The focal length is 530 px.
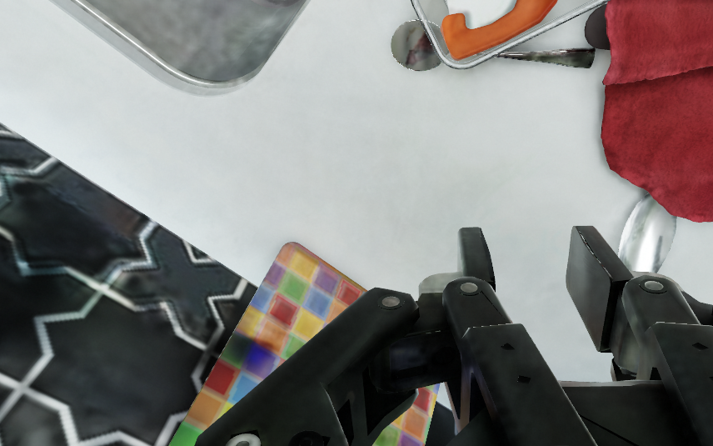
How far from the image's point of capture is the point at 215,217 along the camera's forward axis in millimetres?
559

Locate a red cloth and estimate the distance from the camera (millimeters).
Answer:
[706, 112], 375 millimeters

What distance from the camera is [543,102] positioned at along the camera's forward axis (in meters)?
0.433

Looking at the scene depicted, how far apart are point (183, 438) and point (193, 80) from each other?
0.306m

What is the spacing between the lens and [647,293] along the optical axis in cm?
11.4

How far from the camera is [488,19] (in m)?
0.362

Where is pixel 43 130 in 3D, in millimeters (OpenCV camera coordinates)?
(-292, -86, 533)

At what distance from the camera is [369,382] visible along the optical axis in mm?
127

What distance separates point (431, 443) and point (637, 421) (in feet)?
1.916

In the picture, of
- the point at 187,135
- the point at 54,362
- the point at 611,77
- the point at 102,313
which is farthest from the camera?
the point at 187,135

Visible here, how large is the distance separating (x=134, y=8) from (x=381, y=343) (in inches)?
19.86

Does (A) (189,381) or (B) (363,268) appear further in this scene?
(B) (363,268)

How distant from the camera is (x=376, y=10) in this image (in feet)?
1.367

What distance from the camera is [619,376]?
0.400 ft

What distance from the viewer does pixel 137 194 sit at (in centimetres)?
55.9

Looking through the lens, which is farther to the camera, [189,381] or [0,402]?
[189,381]

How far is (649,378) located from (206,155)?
0.474 metres

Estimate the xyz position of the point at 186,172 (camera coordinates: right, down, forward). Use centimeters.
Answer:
(-16.2, -4.8, 53.3)
